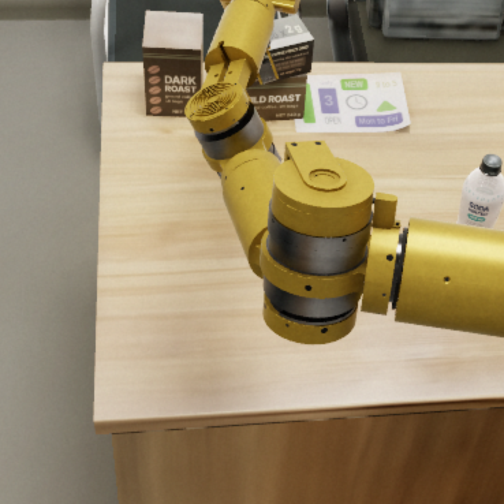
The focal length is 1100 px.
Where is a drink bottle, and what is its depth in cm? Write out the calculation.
Location: (482, 197)
Edge pixels: (461, 193), (503, 200)
Size in pixels = √((503 − 461)² + (200 − 193)²) = 43 px
Real size ≈ 6.5 cm
Distance from the camera = focal length × real size / size in pixels = 1100 × 6.5 / 43 = 166.3 cm
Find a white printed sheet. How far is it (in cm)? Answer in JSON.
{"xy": [344, 109], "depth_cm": 199.6}
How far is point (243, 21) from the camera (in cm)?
136.6
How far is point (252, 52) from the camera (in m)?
1.341
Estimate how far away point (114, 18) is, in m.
2.714
